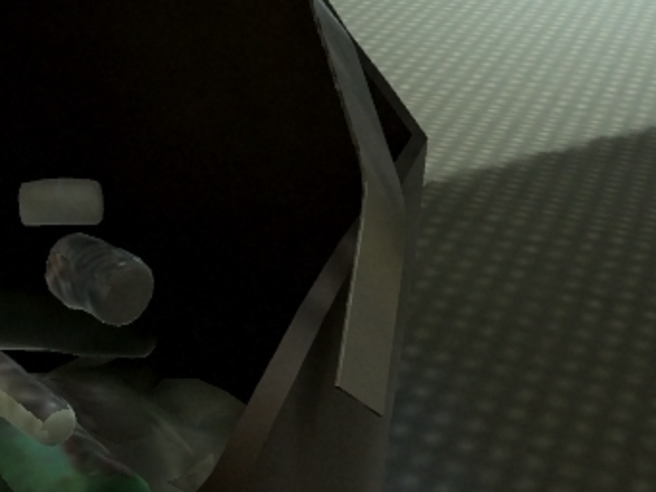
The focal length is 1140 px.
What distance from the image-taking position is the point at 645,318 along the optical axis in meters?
0.965

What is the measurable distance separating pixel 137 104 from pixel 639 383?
61.5 cm

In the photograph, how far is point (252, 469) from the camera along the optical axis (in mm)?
230

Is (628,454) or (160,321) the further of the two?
(628,454)

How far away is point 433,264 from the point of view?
1045 millimetres

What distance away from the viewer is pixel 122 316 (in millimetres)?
340

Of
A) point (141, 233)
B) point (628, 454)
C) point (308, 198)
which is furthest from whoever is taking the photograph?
point (628, 454)

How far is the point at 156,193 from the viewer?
37.7 centimetres

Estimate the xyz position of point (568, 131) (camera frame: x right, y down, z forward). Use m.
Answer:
(0.285, -0.136, 1.345)

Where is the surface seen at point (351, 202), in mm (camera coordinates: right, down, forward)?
(7, -13, 354)

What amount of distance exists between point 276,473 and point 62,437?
0.178ft

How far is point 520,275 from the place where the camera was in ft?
3.374

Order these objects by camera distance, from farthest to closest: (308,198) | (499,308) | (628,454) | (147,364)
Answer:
(499,308)
(628,454)
(147,364)
(308,198)

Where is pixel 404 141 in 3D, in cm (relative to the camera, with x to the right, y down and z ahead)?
(2.3, -3.1, 33.8)

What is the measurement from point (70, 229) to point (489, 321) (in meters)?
0.615

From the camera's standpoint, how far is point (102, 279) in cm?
33.3

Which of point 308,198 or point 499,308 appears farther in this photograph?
point 499,308

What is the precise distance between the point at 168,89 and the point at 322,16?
0.238ft

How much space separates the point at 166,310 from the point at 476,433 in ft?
1.520

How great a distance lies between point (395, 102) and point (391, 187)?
0.184 ft

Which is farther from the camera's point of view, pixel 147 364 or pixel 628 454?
pixel 628 454

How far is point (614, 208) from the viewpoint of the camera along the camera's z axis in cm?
115.9

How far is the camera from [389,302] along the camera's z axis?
0.275 metres
